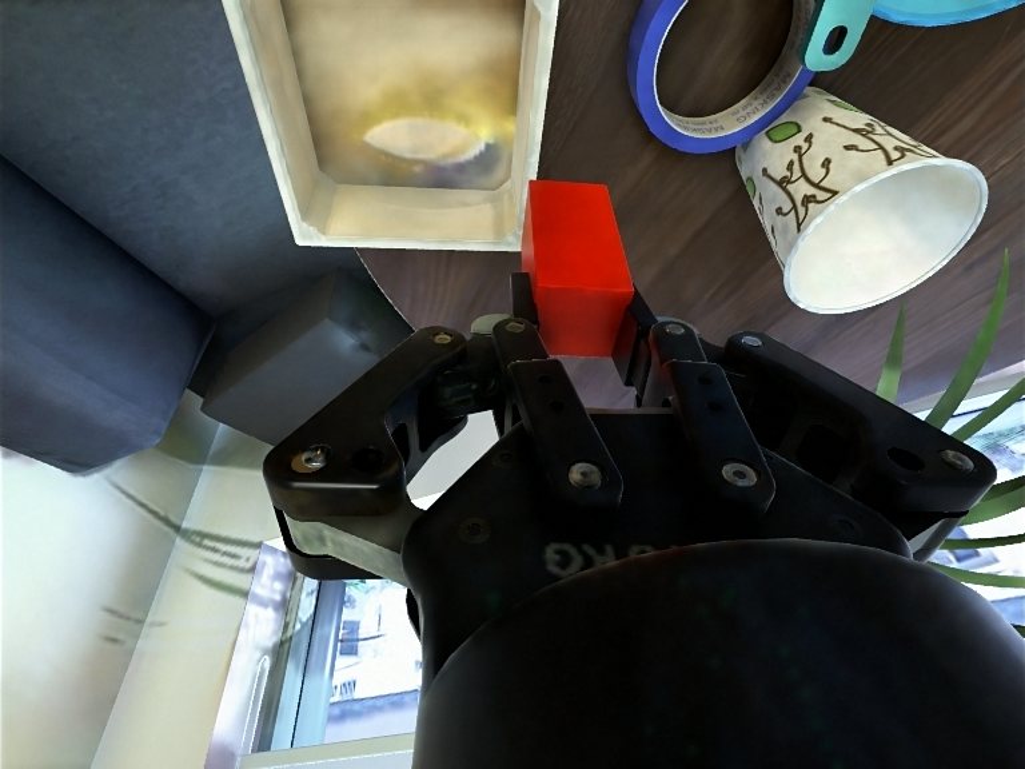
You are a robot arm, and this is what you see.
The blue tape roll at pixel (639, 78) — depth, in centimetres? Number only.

25.7

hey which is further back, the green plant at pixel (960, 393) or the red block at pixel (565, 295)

green plant

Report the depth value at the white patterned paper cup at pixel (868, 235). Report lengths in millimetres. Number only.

286

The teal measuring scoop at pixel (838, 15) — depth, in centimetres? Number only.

20.0

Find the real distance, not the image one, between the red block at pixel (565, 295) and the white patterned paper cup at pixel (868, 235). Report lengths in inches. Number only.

9.7

